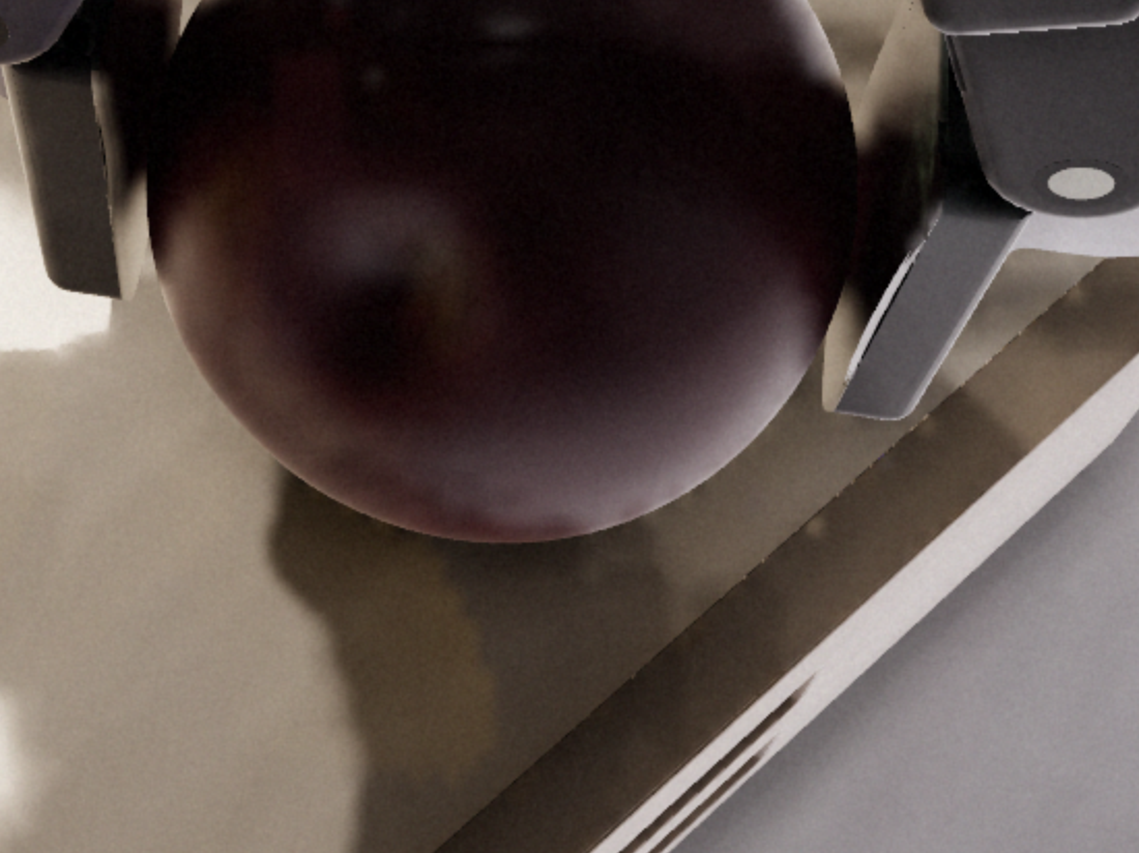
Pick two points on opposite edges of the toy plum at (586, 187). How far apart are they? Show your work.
Actual span ≈ 5.1 cm
Edges: (147, 187), (856, 187)
Span in pixels = 856 - 147 = 709 px
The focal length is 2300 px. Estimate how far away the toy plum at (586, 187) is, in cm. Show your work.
Distance = focal length * actual span / span in pixels = 2300 * 5.1 / 709 = 16.5 cm
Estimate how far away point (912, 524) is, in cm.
20.4
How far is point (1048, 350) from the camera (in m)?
0.212
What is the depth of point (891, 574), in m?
0.202
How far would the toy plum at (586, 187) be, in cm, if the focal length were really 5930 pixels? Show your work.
Distance = focal length * actual span / span in pixels = 5930 * 5.1 / 709 = 42.7 cm
